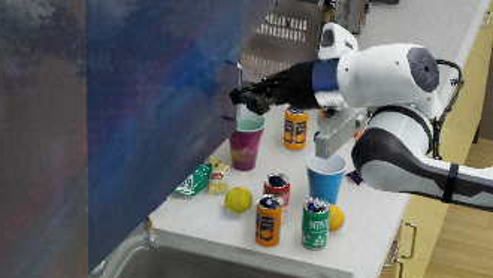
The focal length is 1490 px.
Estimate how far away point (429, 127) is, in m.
2.208
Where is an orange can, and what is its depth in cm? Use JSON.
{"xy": [263, 229], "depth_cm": 311.0}
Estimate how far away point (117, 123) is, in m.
2.044
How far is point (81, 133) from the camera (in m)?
1.946
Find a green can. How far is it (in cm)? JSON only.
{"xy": [309, 229], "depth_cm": 311.0}
